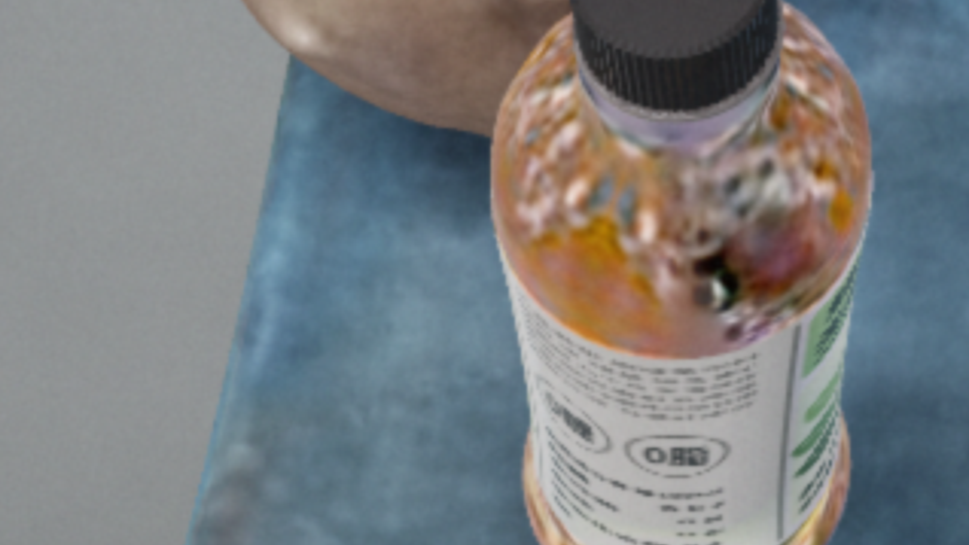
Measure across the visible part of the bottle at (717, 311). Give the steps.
Real size ~ 5.7 cm
Edge pixels: (518, 332), (852, 297)
Size in the image = sqrt((852 - 518)**2 + (332 - 297)**2) = 336 px
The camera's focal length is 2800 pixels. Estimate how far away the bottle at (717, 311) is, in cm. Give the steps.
Distance from the camera = focal length * real size / size in the image = 2800 * 5.7 / 336 = 47.5 cm
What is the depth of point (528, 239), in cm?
44.6
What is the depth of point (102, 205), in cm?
145.2
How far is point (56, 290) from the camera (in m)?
1.427
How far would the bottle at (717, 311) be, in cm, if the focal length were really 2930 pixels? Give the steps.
Distance from the camera = focal length * real size / size in the image = 2930 * 5.7 / 336 = 49.7 cm
